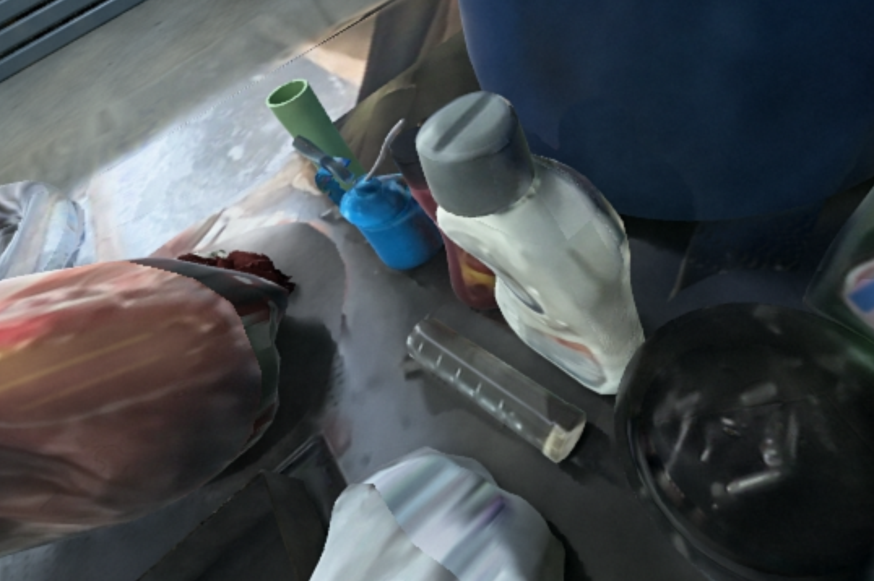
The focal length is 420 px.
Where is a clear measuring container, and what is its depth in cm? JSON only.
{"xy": [514, 398], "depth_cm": 30.3}
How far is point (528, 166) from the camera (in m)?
0.16
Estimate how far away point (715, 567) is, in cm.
20.1
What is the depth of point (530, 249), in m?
0.17
